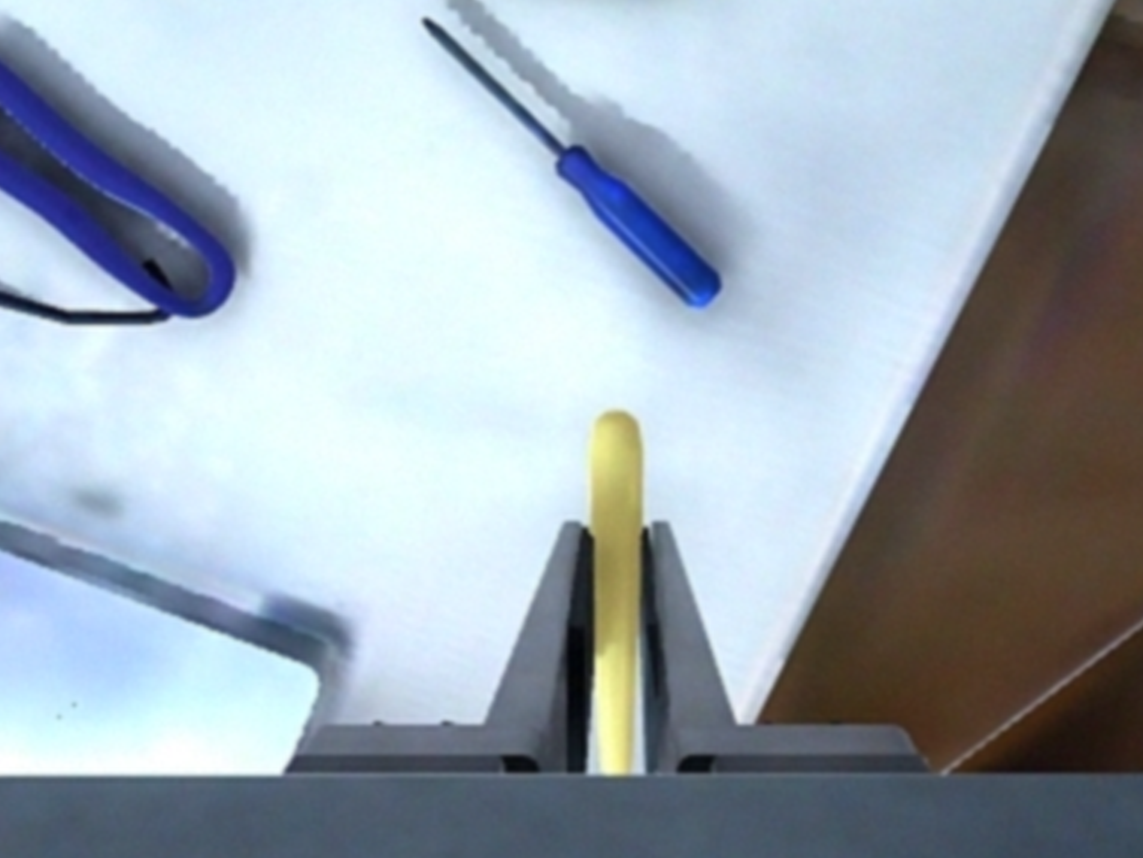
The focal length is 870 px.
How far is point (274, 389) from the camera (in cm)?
22.3
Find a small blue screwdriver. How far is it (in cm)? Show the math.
Position in the image: (677, 268)
Edges: (421, 23), (712, 296)
Span in the image = √((712 − 421)² + (296 − 23)²) = 399 px
Real span ≈ 9.5 cm
Depth = focal length × real span ÷ span in the image = 870 × 9.5 ÷ 399 = 20.7 cm
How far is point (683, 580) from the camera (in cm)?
15.5
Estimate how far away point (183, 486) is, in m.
0.23
